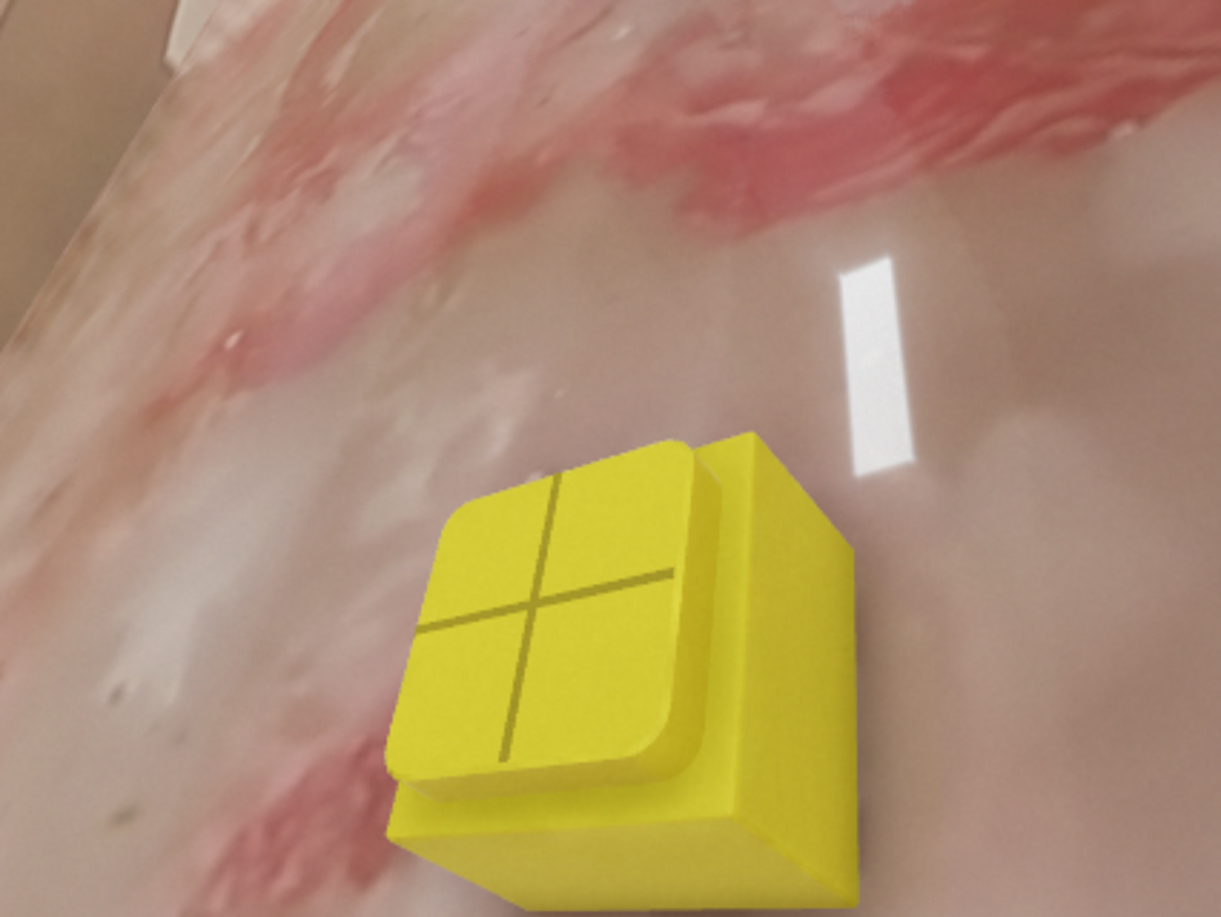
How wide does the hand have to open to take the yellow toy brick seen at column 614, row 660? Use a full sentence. Width-wise, the yellow toy brick seen at column 614, row 660 comes in at 37mm.
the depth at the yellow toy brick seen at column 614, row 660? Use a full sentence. The distance from the camera to the yellow toy brick seen at column 614, row 660 is 73mm.
